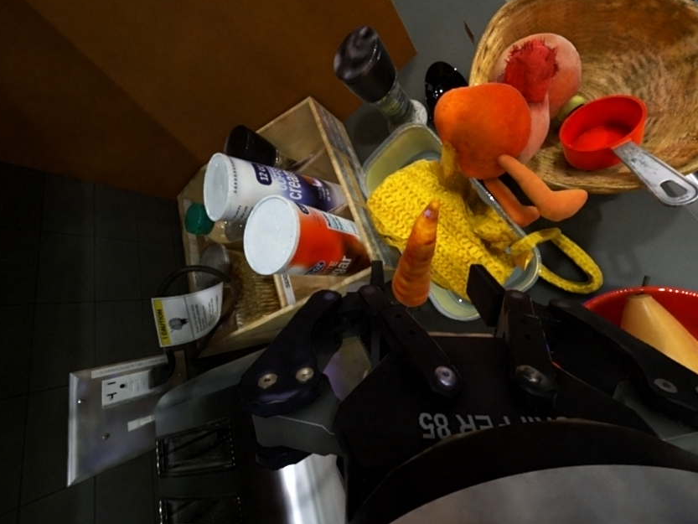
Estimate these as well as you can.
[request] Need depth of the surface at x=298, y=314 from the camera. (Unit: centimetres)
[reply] Approx. 10.6 centimeters.
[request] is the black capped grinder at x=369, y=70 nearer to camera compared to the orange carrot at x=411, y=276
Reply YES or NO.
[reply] NO.
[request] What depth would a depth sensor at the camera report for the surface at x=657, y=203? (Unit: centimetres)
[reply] Approx. 20.9 centimeters.
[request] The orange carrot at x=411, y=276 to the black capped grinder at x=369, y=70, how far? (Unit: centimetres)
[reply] Approx. 21.6 centimeters.
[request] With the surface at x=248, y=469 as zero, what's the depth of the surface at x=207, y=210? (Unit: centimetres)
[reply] Approx. 12.0 centimeters.
